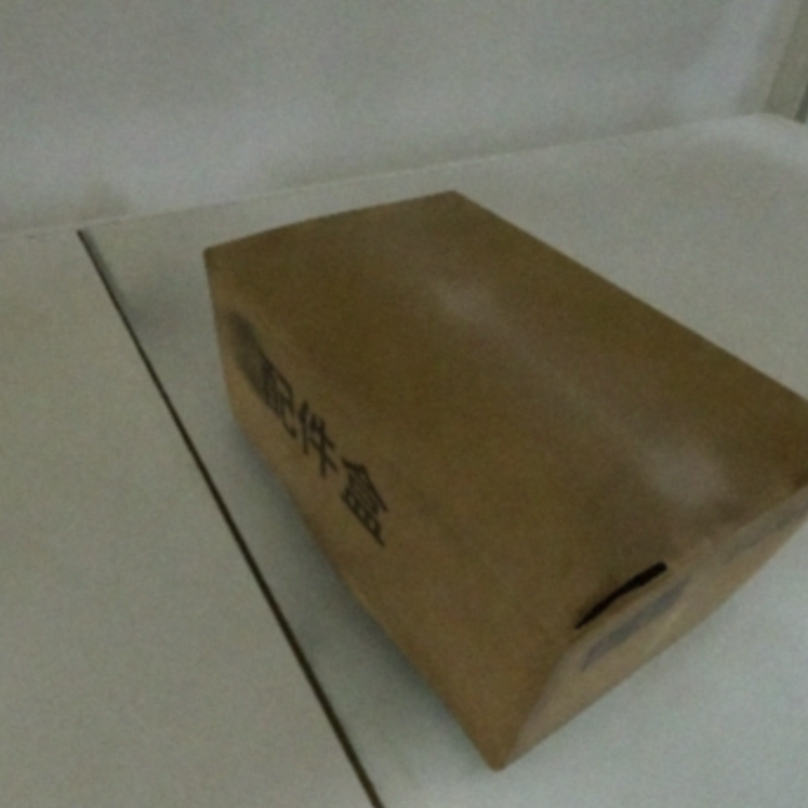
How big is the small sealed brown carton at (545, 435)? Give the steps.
True size ≈ 17.3 cm
Opposite edges: (366, 207), (696, 626)
Size in the image = √((696 - 366)² + (626 - 207)²) = 533 px
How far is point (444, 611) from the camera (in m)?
0.15
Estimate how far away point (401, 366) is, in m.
0.16
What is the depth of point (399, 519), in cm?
14.6
